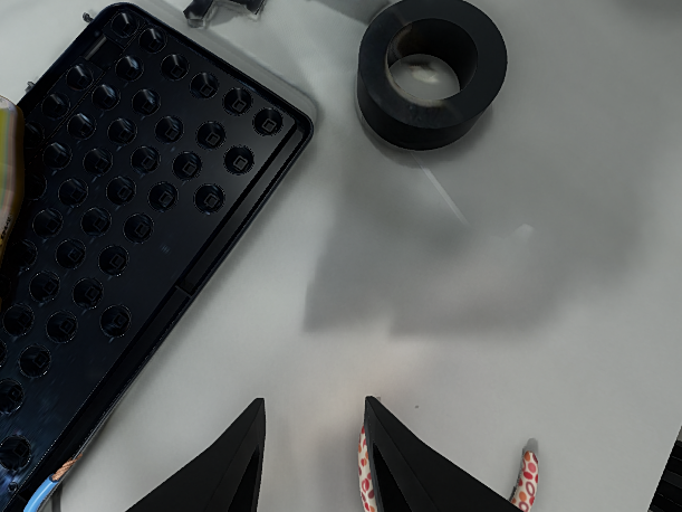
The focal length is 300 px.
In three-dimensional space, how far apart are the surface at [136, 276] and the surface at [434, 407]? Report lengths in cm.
15.1 centimeters
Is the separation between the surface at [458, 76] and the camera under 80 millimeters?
no
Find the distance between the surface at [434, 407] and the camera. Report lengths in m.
0.137 meters
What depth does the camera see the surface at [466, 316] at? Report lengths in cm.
14.6 centimeters
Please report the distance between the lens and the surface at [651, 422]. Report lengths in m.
0.142 meters
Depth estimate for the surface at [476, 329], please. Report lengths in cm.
14.5 centimeters
